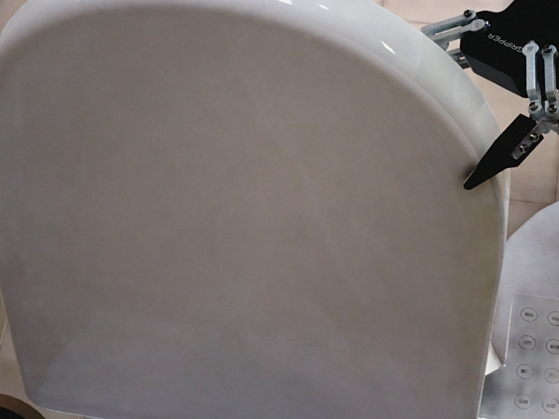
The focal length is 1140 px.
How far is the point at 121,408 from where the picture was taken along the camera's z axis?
988 mm

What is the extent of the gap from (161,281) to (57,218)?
9.2cm

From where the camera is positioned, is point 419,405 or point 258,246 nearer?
point 258,246

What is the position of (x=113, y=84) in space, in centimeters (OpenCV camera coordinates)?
(-10.7, -8.1, 73.5)

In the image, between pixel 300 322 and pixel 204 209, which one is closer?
pixel 204 209

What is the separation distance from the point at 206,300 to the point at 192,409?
13.6cm

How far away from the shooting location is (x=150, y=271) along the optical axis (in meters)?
0.868

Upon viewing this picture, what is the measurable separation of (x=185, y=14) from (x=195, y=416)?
417 millimetres

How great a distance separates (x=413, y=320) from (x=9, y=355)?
0.978 m

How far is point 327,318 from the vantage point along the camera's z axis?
86.3 centimetres

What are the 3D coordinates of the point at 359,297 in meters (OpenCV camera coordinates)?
(0.059, 0.065, 0.840)

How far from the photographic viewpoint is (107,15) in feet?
2.274

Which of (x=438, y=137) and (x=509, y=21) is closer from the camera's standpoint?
(x=438, y=137)

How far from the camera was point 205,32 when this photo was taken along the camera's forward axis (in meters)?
0.685

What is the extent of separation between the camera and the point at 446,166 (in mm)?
736

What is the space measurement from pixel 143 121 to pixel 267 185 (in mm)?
95

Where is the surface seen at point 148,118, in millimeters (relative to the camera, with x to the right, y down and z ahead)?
(-87, -60, 752)

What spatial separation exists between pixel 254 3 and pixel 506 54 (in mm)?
196

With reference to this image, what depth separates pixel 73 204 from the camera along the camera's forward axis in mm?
835

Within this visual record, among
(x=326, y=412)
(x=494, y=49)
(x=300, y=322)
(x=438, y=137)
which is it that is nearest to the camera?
(x=438, y=137)

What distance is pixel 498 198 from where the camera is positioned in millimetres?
764

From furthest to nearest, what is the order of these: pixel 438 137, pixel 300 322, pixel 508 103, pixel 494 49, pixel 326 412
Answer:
pixel 508 103 → pixel 326 412 → pixel 300 322 → pixel 494 49 → pixel 438 137

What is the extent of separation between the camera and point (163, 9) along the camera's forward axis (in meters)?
0.680
